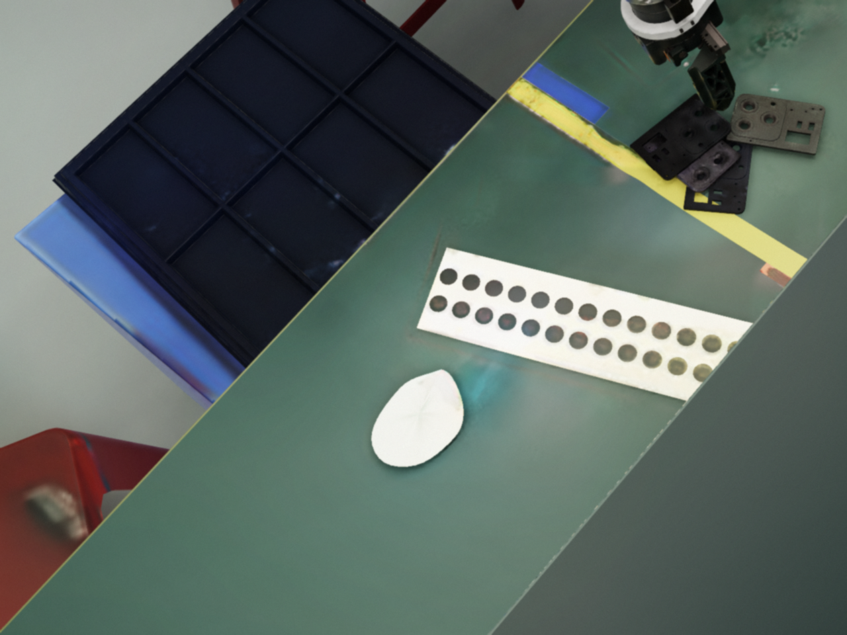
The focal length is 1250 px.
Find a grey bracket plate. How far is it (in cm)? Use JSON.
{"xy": [780, 110], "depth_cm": 107.1}
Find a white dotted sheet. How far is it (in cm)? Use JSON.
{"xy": [519, 325], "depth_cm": 104.4}
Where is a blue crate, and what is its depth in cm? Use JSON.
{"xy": [159, 329], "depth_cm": 135.8}
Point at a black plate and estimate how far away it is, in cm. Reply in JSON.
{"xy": [680, 147], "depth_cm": 107.1}
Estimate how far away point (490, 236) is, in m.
1.08
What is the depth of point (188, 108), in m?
1.45
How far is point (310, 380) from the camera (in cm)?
106.5
